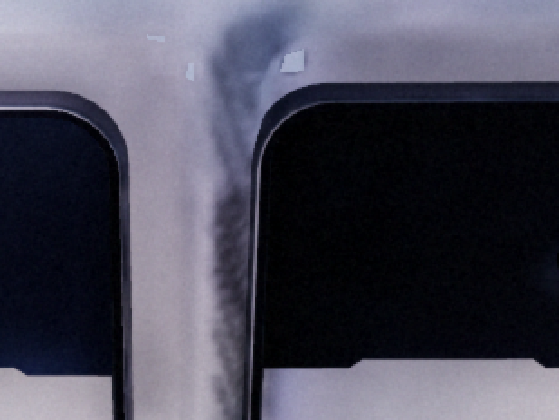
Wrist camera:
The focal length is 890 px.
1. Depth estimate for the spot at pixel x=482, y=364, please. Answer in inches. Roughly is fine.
6 inches
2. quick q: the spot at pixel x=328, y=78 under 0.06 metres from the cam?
no
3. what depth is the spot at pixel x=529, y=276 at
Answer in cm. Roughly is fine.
13 centimetres
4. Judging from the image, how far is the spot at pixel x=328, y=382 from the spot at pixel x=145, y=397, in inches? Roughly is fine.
1 inch
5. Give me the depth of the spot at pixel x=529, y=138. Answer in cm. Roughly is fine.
13 centimetres
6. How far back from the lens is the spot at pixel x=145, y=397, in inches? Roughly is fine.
6 inches
